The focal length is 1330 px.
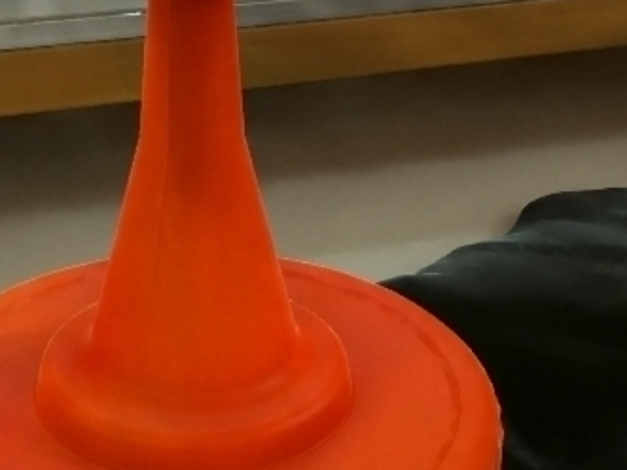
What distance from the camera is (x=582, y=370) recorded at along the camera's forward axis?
42.7cm

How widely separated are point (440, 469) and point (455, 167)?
0.605m

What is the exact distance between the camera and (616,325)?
1.468 feet

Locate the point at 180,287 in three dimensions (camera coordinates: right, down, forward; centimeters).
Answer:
(-0.8, 0.3, 8.0)

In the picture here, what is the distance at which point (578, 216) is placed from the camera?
58.7 cm

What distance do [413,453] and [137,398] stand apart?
1.7 centimetres

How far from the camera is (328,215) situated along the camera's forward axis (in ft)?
2.031

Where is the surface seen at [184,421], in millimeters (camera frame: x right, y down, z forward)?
(-8, 11, 80)

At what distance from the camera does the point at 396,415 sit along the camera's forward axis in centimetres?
8.7

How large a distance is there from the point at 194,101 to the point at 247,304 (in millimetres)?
13

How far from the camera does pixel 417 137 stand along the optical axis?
720mm

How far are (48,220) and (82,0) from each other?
0.125 meters

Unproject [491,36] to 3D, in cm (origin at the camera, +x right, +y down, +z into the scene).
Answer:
(7.7, -8.5, 57.9)

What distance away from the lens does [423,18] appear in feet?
1.843

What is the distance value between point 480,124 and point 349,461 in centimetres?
67.2

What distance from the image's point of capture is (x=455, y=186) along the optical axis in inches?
25.87

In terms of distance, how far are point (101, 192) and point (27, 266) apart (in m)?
0.086

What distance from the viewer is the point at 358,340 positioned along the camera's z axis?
0.095m
